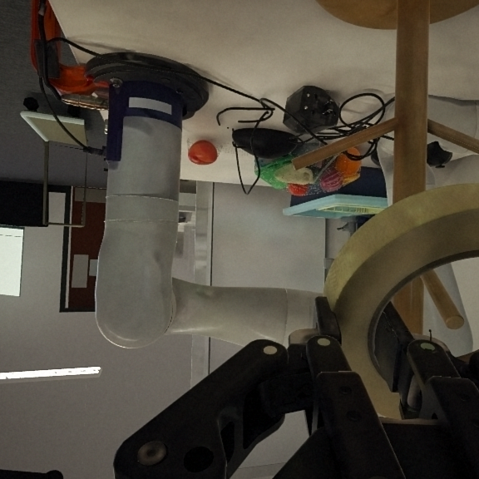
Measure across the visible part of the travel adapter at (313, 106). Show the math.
Real size ≈ 7.3 cm
Endpoints: (295, 91), (335, 125)
Size in pixels = √((335 − 295)² + (125 − 91)²) = 52 px
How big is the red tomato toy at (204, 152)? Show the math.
Real size ≈ 5.8 cm
Endpoints: (188, 152), (216, 152)
Size in pixels = 216 − 188 = 28 px
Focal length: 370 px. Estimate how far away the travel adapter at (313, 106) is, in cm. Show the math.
Distance = focal length × real size / size in pixels = 370 × 7.3 / 52 = 51.9 cm
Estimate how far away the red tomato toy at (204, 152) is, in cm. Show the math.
Distance = focal length × real size / size in pixels = 370 × 5.8 / 28 = 76.6 cm
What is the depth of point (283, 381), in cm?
11.5
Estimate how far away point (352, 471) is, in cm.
7.2
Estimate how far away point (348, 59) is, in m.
0.434
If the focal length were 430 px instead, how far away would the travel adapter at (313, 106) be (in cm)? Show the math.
Distance = focal length × real size / size in pixels = 430 × 7.3 / 52 = 60.4 cm
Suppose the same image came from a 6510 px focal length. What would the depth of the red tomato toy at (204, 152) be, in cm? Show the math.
Distance = focal length × real size / size in pixels = 6510 × 5.8 / 28 = 1348.5 cm
